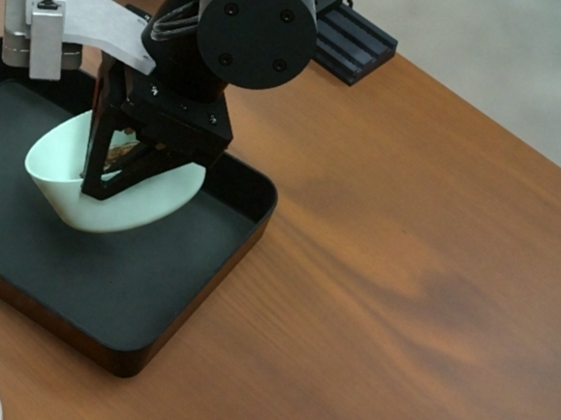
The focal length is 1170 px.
Input: Say the depth of pixel column 187, row 403. No need to be exact.
Output: 77 centimetres
Input: Need depth of pixel column 197, row 361 from the camera. No need to be exact.
Output: 79 centimetres
Input: Does pixel column 297, row 16 or pixel column 531, row 334 sit farther from the camera?
Output: pixel column 531, row 334
Input: how far is it pixel column 352, row 319 to pixel column 297, row 16
No need to be exact.
Output: 34 centimetres
Input: which one closer to camera, pixel column 382, row 406 or pixel column 514, row 84?
Output: pixel column 382, row 406
